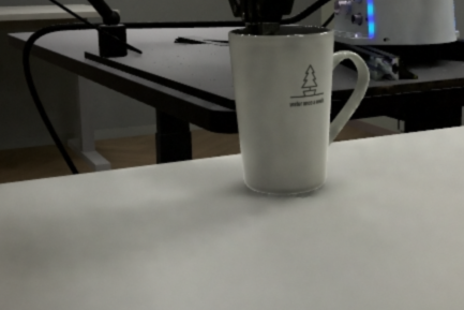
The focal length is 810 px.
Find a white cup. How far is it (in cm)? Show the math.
Position in the image: (279, 142)
Edge pixels: (295, 25), (313, 189)
Size in the image = √((313 - 295)² + (189 - 25)²) = 165 px
Physical size ≈ 14.1 cm
Depth = focal length × physical size / size in the image = 810 × 14.1 / 165 = 69.2 cm
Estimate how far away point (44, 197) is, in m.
0.652
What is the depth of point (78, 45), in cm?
158.4
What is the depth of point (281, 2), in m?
0.651
